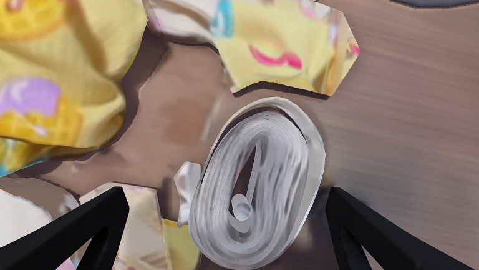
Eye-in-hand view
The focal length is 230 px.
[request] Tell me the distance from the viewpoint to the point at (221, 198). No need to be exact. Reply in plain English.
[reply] The point at (221, 198) is at a depth of 0.14 meters.
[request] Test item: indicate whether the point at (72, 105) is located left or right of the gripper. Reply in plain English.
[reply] Relative to the gripper, the point at (72, 105) is on the left.
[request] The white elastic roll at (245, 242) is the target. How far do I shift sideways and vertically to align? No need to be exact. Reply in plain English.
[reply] Pointing the fingers straight at the white elastic roll calls for a shift of 0.01 meters right and 0.05 meters down.
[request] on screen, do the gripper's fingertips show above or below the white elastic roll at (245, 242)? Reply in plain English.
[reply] The gripper's fingertips appear above the white elastic roll at (245, 242) in the 2D image.
